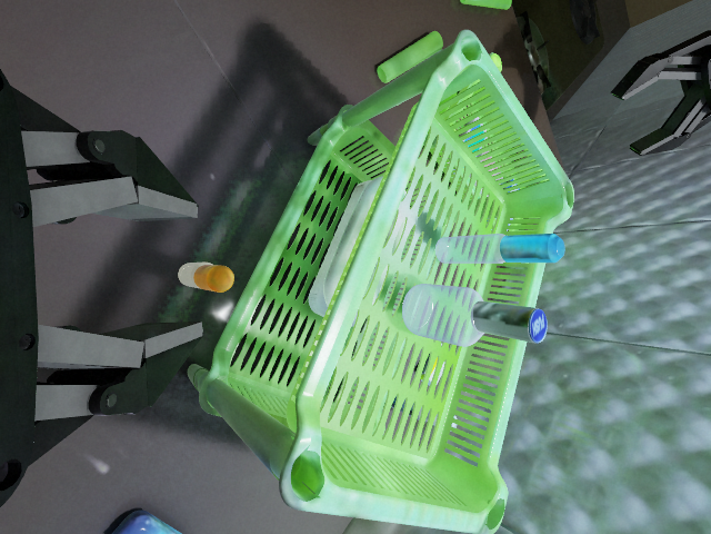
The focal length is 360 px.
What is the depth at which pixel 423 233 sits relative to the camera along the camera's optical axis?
0.290 m

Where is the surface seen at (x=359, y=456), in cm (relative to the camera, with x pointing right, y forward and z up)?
(0.3, 23.4, -12.4)

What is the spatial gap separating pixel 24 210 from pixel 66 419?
58 mm

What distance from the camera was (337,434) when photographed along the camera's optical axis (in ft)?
0.775

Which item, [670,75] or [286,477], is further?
[670,75]

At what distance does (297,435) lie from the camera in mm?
160

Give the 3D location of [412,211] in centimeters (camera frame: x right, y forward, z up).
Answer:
(4.5, 28.2, 4.3)

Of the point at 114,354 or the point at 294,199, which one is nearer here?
the point at 114,354

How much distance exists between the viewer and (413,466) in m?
0.272

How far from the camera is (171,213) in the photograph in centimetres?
13.7

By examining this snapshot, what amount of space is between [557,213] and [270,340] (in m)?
0.298

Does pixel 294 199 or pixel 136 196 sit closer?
pixel 136 196

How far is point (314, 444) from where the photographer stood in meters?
0.164

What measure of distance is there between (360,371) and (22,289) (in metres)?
0.206

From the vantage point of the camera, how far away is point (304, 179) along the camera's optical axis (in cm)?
33.1

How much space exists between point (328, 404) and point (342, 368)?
2.4 cm

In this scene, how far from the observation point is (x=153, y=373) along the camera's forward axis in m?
0.121
